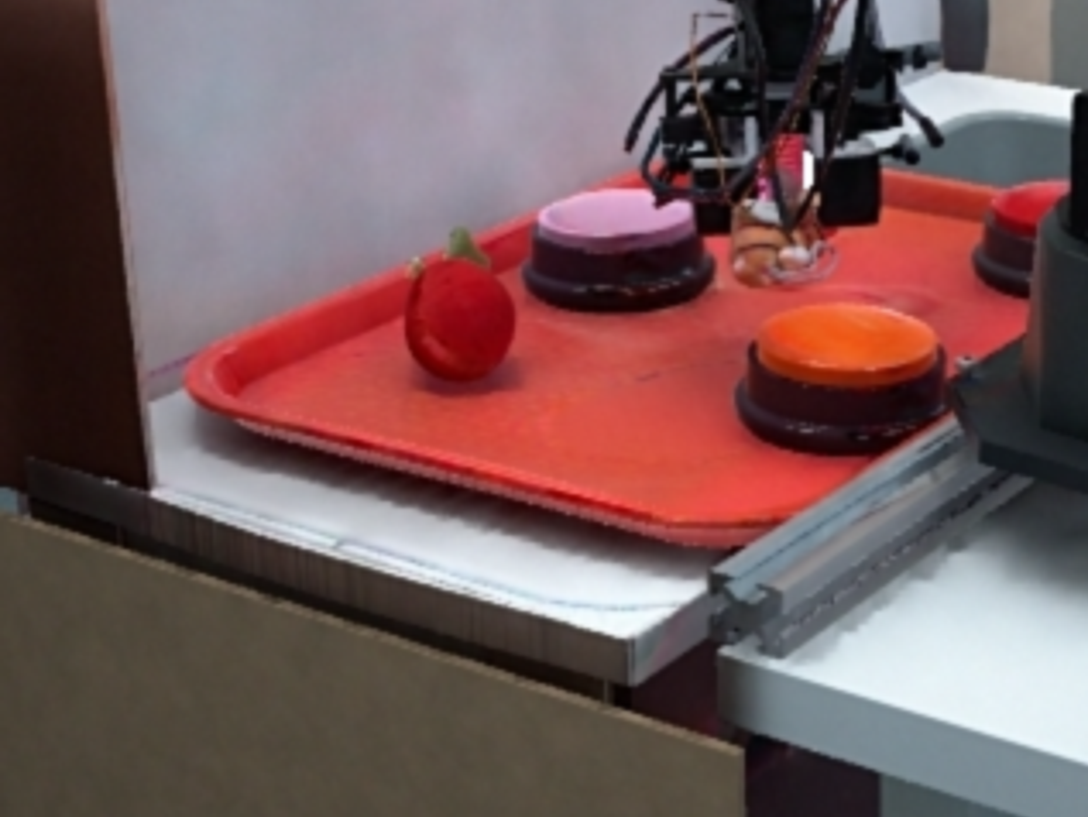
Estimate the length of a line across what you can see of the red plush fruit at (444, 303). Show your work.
Physical size ≈ 4.3 cm
Edges: (404, 303), (513, 303)
Size in the image = 513 - 404 = 109 px
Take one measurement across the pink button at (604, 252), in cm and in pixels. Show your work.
Physical size ≈ 8.1 cm
Edges: (528, 252), (710, 252)
Size in the image = 710 - 528 = 182 px
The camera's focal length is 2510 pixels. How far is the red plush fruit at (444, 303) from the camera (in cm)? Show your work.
Depth = focal length · physical size / size in the image = 2510 · 4.3 / 109 = 99.0 cm
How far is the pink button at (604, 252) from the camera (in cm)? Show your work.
Depth = focal length · physical size / size in the image = 2510 · 8.1 / 182 = 111.7 cm
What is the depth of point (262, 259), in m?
1.070
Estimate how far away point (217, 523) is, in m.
0.907
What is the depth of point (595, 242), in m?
1.096
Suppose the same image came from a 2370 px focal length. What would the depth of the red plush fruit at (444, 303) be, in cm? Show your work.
Depth = focal length · physical size / size in the image = 2370 · 4.3 / 109 = 93.5 cm
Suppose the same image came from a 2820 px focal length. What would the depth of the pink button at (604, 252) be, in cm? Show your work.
Depth = focal length · physical size / size in the image = 2820 · 8.1 / 182 = 125.5 cm
